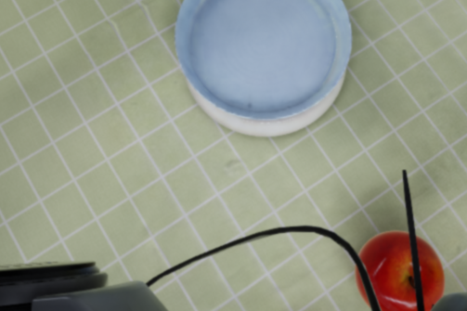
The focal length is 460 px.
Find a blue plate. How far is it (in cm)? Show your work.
Location: (285, 34)
Endpoints: (174, 38), (351, 38)
Span in pixels = 351 - 174 = 177 px
Actual span ≈ 18.6 cm
Distance from the camera = focal length × actual span / span in pixels = 460 × 18.6 / 177 = 48.3 cm
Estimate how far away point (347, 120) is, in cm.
50.6
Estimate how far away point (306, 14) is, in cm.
50.8
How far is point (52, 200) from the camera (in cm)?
47.8
